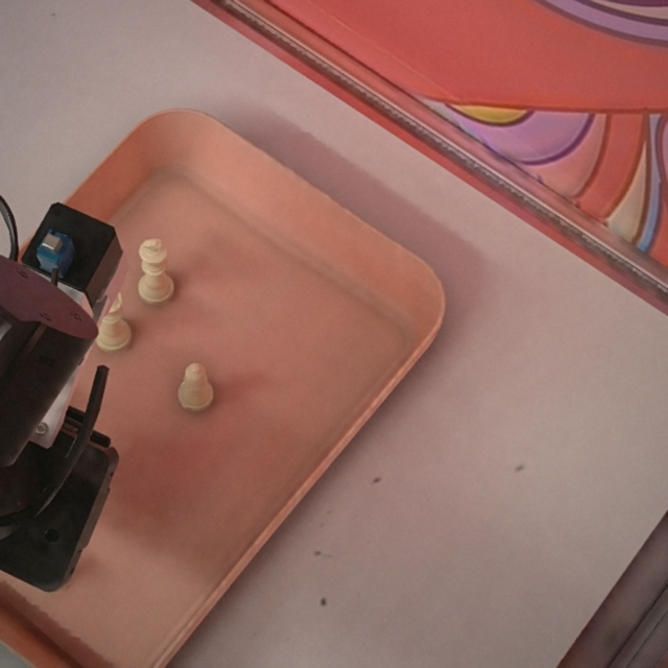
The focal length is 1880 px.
- how far away is point 554,453 from point 513,621
Answer in millimetres. Digits only.
= 89
- Give me the direct distance from point 405,224 to point 362,629. Answer in millimetres. Digits only.
= 220
- Point 405,224 is how far from the camera, in millimetres? Digits only.
= 977
- Please tell me the depth of point 124,575 as seen from the camera. Answer in millimetres. Digits only.
= 882
- Find the real distance, not the image one, between point 124,575 and point 448,146. Answer in millimetres. Digits only.
= 304
- For point 362,629 and point 448,146, which is farther from the camera?
= point 448,146
- Along the viewing direction, how far away is point 436,515, in millimetres? Digits only.
= 907
